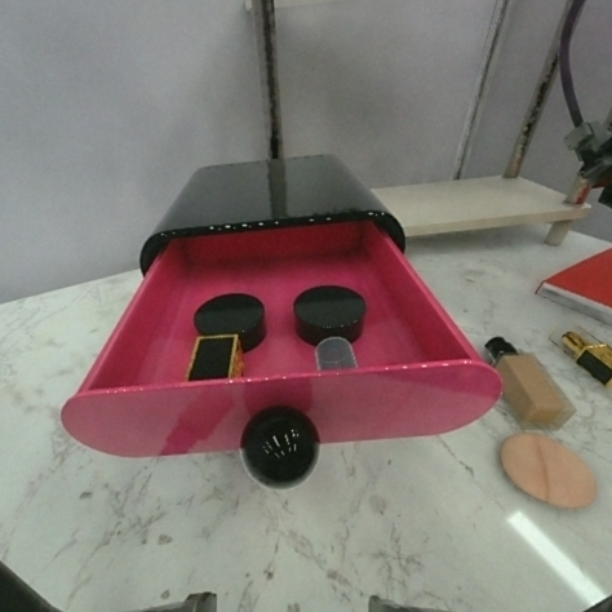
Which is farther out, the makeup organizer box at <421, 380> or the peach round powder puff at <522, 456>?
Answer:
The peach round powder puff is more distant.
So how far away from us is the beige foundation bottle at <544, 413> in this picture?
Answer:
10.6 inches from the camera.
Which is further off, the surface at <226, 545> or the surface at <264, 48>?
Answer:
The surface at <264, 48> is further away.
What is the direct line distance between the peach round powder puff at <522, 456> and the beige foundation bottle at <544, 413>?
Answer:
1.6 inches
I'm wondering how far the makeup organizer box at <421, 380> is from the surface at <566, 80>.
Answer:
13.7 inches or so.
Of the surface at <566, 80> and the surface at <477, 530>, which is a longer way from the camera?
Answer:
Looks like the surface at <566, 80>.
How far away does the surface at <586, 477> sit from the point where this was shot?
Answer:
The surface at <586, 477> sits about 9.6 inches away.
